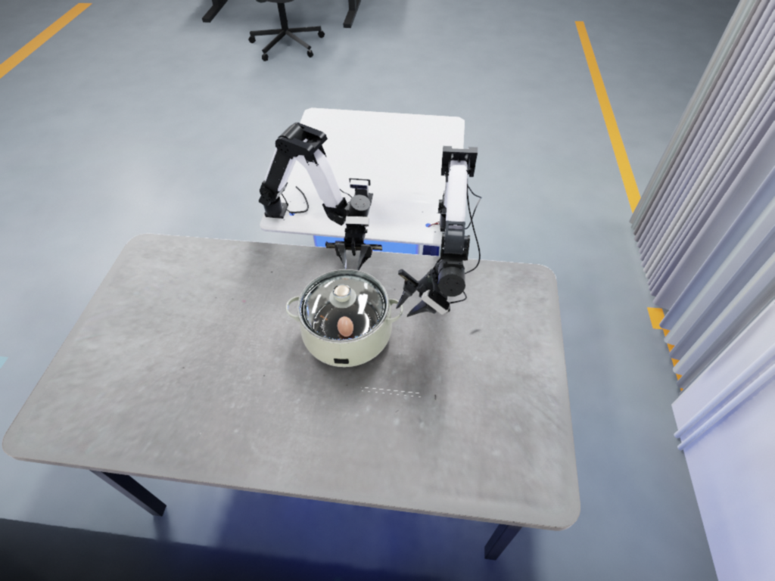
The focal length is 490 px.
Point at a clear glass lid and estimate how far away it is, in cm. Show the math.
Position in the image: (337, 306)
Edges: (297, 306), (388, 306)
Span in the image = 388 - 297 = 91 px
Physical span: about 23.5 cm
Depth = focal length * physical span / span in the image = 490 * 23.5 / 91 = 126.5 cm
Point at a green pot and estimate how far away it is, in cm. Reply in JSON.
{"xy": [365, 349], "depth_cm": 123.4}
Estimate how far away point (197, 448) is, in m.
1.167
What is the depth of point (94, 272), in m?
2.537
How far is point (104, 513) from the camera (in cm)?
178.8
